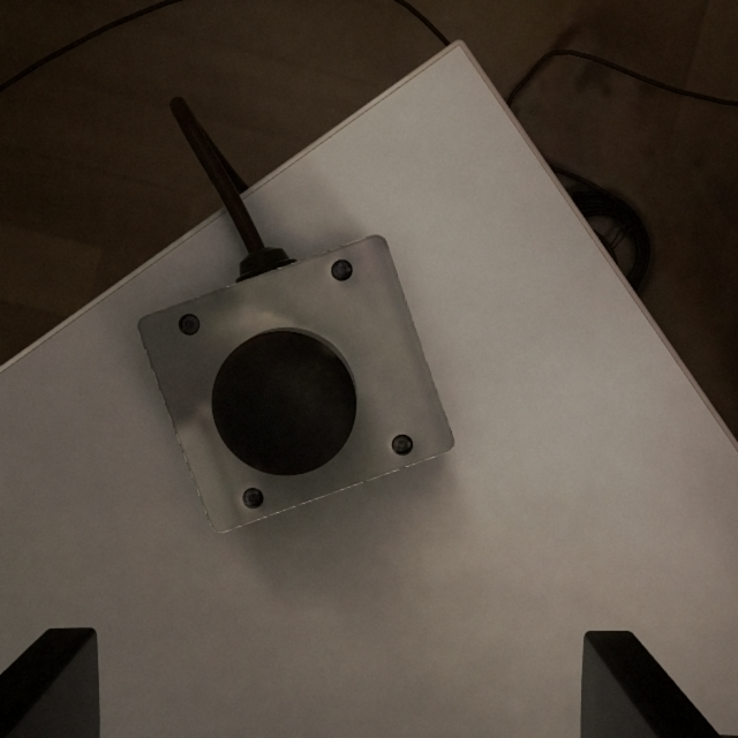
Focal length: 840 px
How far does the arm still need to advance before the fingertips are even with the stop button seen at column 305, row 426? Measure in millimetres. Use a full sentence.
Looking down the gripper's axis, the fingertips are behind the stop button seen at column 305, row 426 by 80 millimetres.
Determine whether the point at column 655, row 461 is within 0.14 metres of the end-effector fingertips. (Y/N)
N.
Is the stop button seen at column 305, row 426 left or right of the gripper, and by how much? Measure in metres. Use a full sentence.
The side offset from the fingertips to the stop button seen at column 305, row 426 works out to 0.012 metres left.
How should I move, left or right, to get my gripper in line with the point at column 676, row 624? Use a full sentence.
Relative to the end effector, the point at column 676, row 624 falls on the right.
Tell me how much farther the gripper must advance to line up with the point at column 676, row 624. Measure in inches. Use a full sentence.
For the fingertips to be even with the point at column 676, row 624, the arm must advance 7.3 inches.
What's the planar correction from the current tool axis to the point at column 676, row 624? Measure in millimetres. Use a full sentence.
To center the point at column 676, row 624 on the tool axis, the gripper moves 122 millimetres right and 64 millimetres down.
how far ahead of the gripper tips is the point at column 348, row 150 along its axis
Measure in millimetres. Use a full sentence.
Along the gripper's pointing direction, the point at column 348, row 150 lies ahead of the fingertips by 185 millimetres.
